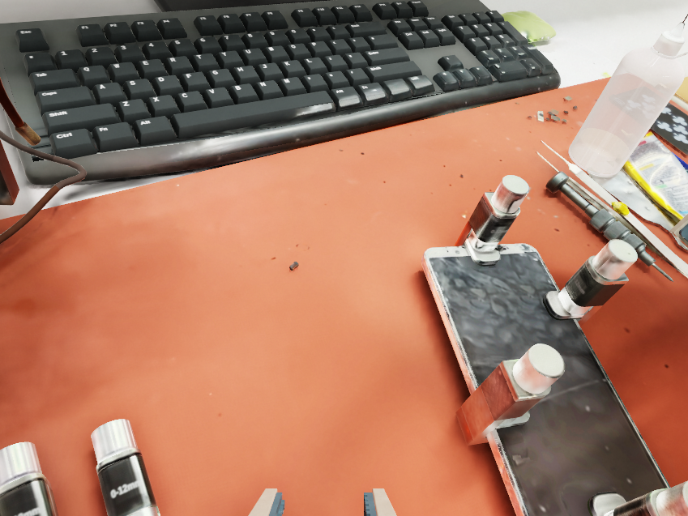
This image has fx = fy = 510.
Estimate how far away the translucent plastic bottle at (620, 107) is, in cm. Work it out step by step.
Actual size ≈ 4.2 cm
Endpoints: (601, 93), (649, 128)
Size in pixels = sqrt((649 - 601)^2 + (128 - 93)^2) = 59 px
Depth = focal length * actual size / size in pixels = 510 * 4.2 / 59 = 36.3 cm
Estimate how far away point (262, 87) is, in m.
0.37
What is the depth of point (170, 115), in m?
0.34
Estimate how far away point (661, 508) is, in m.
0.18
